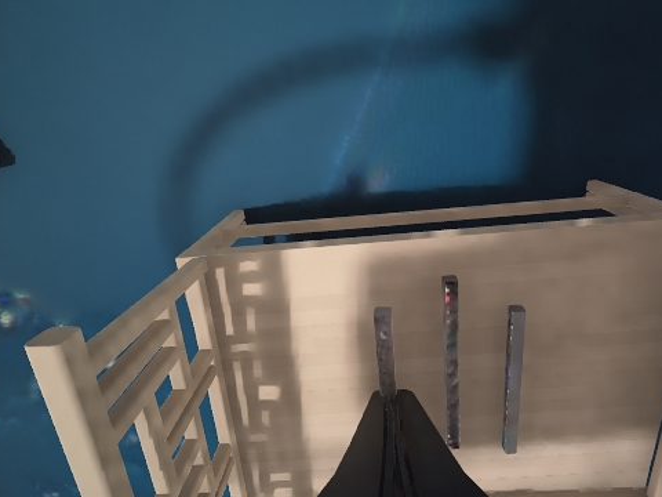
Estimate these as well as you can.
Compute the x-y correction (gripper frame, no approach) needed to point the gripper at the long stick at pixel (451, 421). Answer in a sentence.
It's 0.019m right and 0.018m down.

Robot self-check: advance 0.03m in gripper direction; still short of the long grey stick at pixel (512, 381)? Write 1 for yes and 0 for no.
0

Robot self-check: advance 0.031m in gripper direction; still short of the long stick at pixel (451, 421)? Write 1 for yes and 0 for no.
0

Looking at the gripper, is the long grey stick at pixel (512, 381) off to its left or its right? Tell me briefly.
Going by the photo, right.

